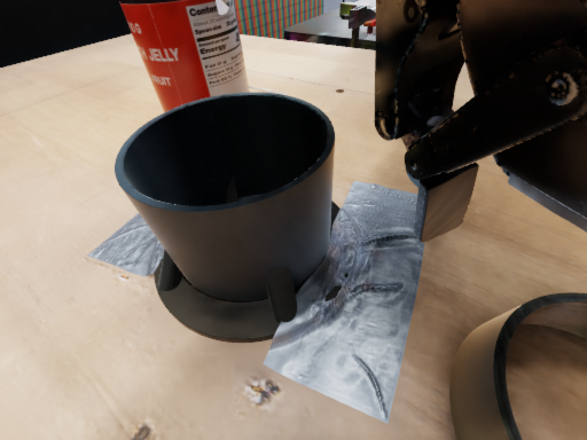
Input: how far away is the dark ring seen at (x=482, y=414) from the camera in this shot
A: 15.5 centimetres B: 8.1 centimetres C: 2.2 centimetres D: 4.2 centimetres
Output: B
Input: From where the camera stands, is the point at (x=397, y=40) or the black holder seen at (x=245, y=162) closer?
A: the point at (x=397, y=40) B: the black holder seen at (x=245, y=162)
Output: A
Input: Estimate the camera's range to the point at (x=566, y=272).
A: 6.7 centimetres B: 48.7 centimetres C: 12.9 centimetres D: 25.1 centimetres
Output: C
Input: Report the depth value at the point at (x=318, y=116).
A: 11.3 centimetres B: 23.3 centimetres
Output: A
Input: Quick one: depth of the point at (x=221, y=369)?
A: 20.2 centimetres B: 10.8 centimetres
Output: B
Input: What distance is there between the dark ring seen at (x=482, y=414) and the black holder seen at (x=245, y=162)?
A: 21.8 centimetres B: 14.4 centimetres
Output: B
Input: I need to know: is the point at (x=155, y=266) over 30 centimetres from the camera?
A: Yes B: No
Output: B
